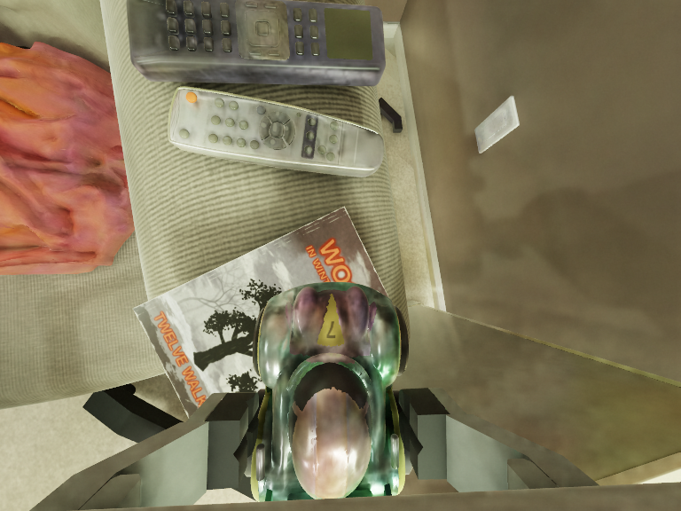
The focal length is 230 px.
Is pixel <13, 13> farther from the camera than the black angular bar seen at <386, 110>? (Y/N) N
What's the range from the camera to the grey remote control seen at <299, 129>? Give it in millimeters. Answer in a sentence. The estimated depth of the grey remote control seen at <299, 129> from the camera is 182 millimeters.
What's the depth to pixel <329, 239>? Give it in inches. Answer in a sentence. Pixel <329, 239> has a depth from the camera of 6.9 inches.
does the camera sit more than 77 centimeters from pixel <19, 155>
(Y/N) N
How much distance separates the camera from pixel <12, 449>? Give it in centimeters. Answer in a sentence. In camera coordinates, pixel <12, 449> has a depth of 72.5 centimeters.
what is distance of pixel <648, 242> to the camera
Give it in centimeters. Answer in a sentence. Pixel <648, 242> is at a depth of 33.0 centimeters.
